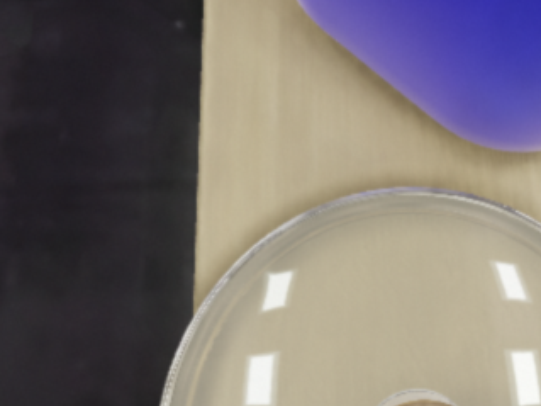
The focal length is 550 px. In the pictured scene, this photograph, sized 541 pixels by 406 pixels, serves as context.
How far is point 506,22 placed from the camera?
10.6 centimetres

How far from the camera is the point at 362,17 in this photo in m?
0.166

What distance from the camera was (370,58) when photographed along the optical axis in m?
0.193

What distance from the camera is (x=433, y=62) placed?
0.493ft

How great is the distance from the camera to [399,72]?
0.592 feet

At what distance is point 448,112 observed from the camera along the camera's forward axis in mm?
176

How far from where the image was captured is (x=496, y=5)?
0.340 feet

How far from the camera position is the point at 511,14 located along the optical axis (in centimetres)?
10.2
